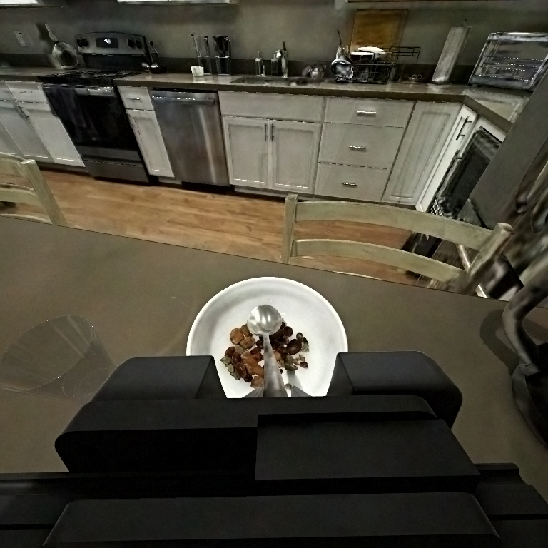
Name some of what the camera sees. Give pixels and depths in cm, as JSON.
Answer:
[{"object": "chair", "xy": [484, 237], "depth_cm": 48.4}, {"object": "silver spoon", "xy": [265, 322], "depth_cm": 28.1}]

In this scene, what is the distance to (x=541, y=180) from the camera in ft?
2.284

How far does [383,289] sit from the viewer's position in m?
0.384

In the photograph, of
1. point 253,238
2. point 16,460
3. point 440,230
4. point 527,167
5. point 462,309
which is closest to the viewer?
point 16,460

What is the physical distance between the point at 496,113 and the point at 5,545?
1852mm

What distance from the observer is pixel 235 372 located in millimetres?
263

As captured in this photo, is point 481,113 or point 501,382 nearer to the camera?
point 501,382

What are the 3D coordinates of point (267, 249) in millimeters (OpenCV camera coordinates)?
(-47, -193, 1879)

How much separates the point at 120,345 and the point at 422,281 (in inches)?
57.72

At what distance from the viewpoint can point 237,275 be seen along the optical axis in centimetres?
40.7

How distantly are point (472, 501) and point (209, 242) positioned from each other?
200.2 centimetres

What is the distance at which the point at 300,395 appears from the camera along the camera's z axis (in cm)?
11.4

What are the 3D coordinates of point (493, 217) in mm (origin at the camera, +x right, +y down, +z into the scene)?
(786, -201, 860)

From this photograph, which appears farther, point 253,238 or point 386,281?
point 253,238

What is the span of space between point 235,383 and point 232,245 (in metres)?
1.720

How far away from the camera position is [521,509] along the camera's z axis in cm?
3.2

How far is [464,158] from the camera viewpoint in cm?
145.2

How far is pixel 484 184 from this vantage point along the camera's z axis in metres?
0.944
